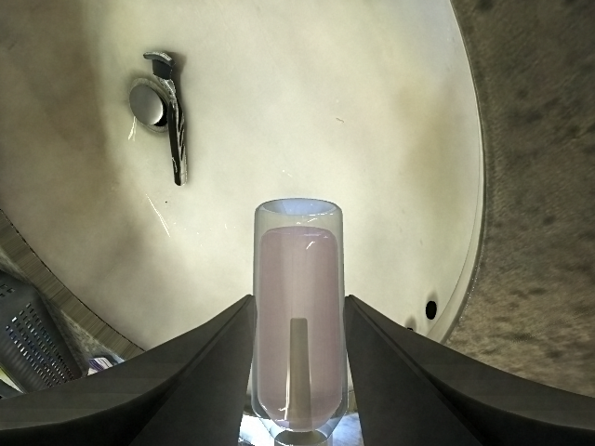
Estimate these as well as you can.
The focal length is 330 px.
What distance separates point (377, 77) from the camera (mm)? 199 millimetres
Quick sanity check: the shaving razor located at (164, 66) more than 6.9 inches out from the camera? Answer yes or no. yes
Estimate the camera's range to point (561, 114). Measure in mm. 92 millimetres
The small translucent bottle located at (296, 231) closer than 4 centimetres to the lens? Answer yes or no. no
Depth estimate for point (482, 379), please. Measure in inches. 1.8 inches
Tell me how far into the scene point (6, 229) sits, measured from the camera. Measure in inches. 11.5 inches
